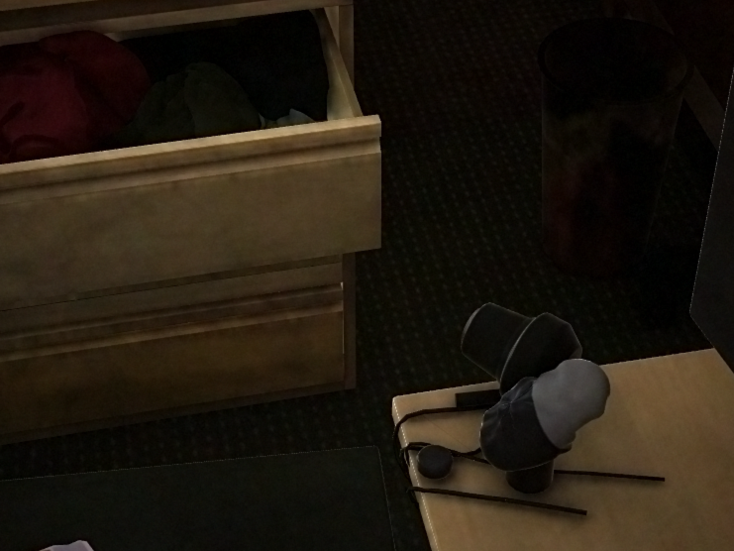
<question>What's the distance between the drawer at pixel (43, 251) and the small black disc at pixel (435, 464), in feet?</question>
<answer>I'd say 2.3 feet.</answer>
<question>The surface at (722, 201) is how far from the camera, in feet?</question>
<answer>Its depth is about 4.3 feet.</answer>
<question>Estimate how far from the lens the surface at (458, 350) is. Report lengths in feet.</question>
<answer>Looks like 8.7 feet.</answer>
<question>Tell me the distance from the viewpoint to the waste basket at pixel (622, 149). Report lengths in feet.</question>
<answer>About 8.5 feet.</answer>
